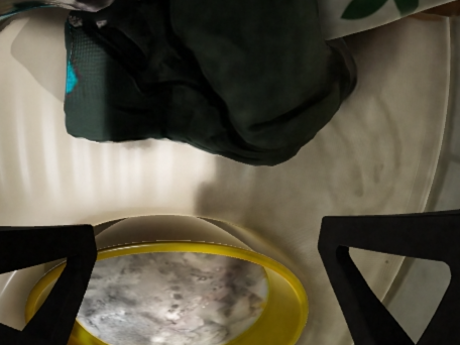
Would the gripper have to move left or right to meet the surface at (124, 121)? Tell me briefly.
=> Left, that's it.
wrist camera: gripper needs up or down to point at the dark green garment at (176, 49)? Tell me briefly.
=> Up, in the camera frame.
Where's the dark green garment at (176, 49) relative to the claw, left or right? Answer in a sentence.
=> I'm going with left.
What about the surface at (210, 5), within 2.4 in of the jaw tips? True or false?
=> false
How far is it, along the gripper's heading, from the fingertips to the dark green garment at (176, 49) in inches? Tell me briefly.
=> 1.6 in ahead.
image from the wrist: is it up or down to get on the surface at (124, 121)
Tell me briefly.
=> Up in the wrist-cam view.
